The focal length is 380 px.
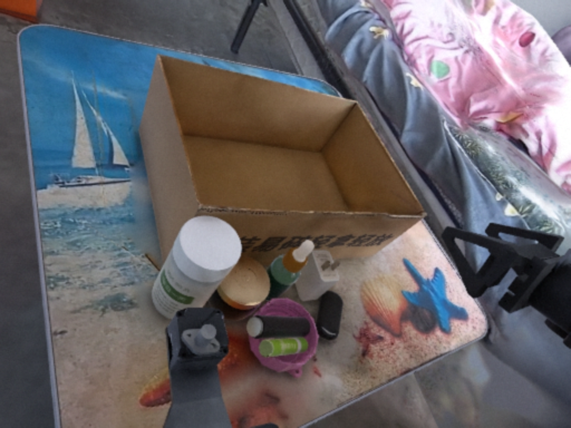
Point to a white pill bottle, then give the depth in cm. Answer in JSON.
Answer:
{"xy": [174, 287], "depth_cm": 31.3}

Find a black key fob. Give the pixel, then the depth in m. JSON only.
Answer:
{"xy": [325, 318], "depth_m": 0.420}

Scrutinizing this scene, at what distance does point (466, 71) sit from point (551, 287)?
28.73 inches

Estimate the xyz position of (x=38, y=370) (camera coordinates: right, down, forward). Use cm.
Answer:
(-42.5, 27.0, 65.6)

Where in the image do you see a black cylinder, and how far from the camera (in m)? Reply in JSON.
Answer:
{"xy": [268, 323], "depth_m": 0.343}

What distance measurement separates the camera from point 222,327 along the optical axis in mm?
199

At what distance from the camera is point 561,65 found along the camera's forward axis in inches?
45.61

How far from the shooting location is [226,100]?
48.1cm

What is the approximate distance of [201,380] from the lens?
0.645 ft

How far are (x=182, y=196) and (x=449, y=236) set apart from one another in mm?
294

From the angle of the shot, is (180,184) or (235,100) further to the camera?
(235,100)

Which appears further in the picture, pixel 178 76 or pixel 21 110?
pixel 21 110

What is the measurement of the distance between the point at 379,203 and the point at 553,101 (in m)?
0.739

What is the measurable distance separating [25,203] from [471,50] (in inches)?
44.51

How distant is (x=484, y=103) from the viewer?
86.9cm

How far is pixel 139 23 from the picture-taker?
1.424 meters

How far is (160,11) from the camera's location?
1.542 meters

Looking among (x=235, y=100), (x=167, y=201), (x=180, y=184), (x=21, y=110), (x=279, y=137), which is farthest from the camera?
(x=21, y=110)

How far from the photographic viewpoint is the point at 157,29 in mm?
1457

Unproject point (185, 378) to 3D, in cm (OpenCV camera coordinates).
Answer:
(-5.1, 8.4, 19.4)
